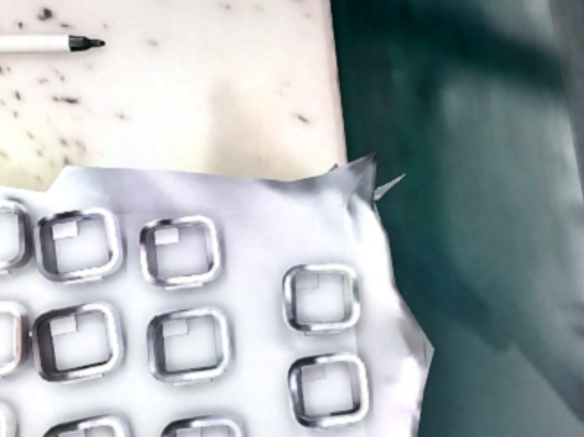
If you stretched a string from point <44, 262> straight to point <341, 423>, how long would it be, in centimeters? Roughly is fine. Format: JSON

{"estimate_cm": 21}

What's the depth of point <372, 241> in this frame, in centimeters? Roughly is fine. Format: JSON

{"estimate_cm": 35}

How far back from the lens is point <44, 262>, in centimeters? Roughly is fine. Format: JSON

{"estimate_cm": 33}

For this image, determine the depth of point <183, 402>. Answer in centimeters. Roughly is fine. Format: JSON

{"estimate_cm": 33}

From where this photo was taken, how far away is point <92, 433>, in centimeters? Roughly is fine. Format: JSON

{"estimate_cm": 32}

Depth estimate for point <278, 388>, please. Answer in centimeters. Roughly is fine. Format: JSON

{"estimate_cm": 34}

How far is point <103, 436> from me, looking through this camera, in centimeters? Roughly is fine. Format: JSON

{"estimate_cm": 32}

